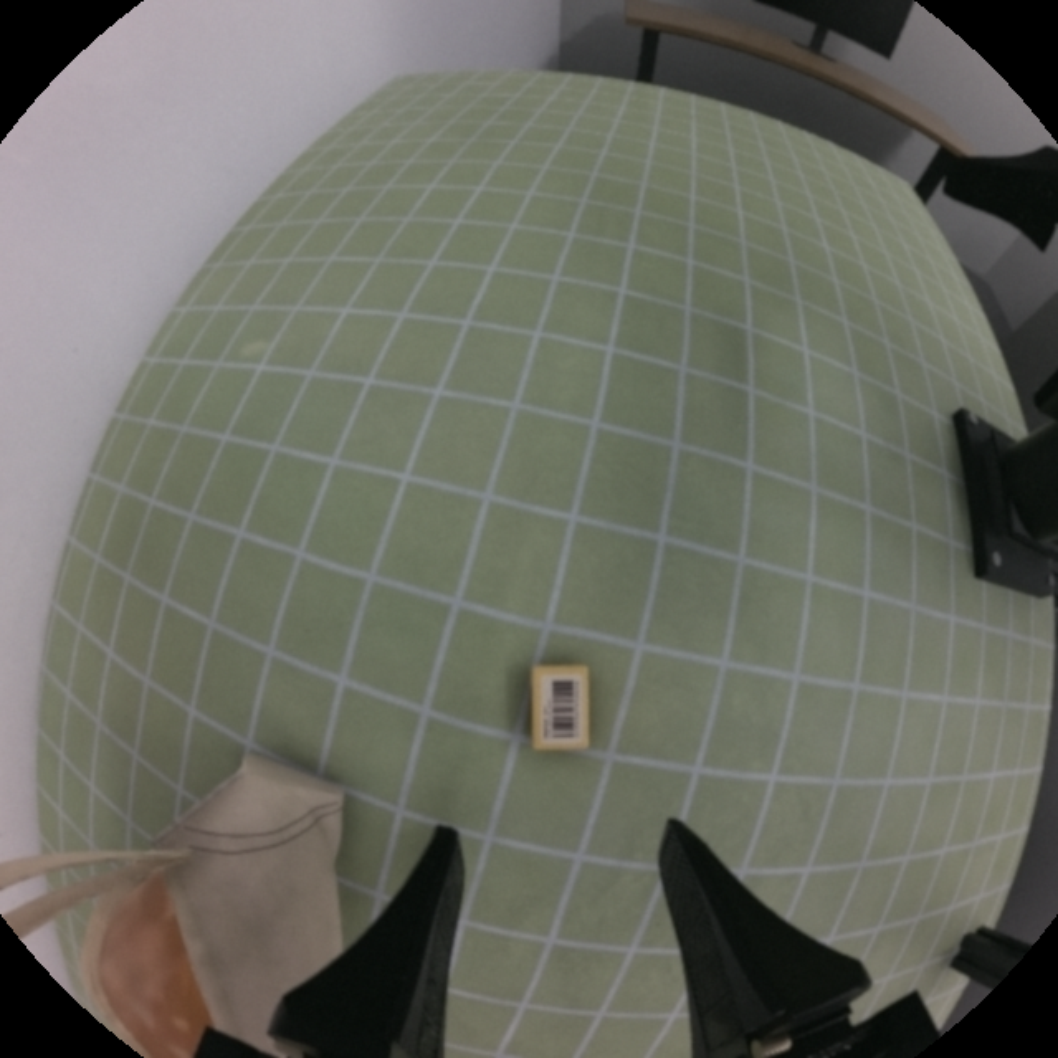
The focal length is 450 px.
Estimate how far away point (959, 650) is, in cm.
17.4
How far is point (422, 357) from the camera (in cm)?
22.4
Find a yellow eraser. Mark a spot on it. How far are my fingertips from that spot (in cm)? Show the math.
Where the fingertips would meet: at (562, 844), depth ≈ 10.3 cm
Yellow eraser: at (567, 728), depth ≈ 16.0 cm
Forward = object depth − fingertip depth = 16.0 − 10.3 = 5.7 cm
Right of the fingertips ≈ 0.5 cm
Down from the fingertips ≈ -1.1 cm
Total distance = √(forward² + right² + down²) = √(5.7² + 0.5² + (-1.1)²) = 5.8 cm
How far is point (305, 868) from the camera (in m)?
0.112
